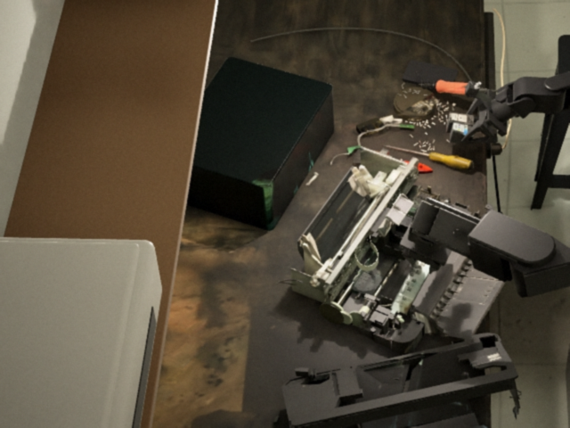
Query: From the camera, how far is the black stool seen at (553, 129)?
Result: about 4.19 metres
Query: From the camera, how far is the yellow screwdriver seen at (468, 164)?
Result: about 3.49 metres
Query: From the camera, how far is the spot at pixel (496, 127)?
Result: about 3.39 metres
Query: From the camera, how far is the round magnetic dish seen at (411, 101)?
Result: about 3.65 metres
